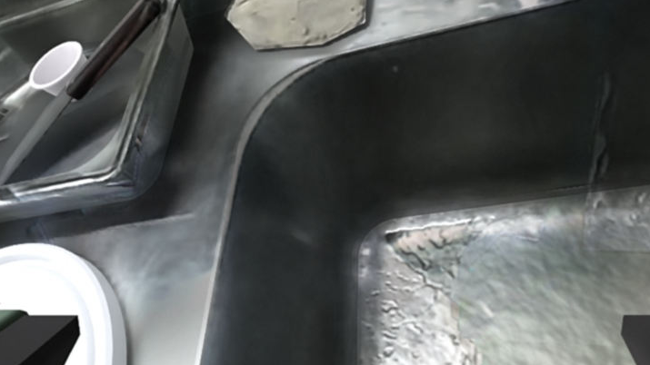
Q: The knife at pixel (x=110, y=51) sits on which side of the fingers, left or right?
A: left
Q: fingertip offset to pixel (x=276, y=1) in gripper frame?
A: left: 62 millimeters / up: 129 millimeters / forward: 414 millimeters
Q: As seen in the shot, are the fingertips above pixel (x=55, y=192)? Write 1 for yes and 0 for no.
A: 0
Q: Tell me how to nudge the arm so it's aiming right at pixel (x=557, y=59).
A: right: 185 millimeters / up: 71 millimeters
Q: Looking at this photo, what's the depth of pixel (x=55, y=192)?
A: approximately 351 millimeters
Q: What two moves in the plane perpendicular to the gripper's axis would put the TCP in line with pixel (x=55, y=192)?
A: left: 210 millimeters / down: 29 millimeters
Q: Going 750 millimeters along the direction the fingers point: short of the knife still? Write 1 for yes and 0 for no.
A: 0
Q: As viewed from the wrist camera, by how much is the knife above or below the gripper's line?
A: up: 79 millimeters
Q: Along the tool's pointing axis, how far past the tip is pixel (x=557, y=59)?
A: approximately 350 millimeters
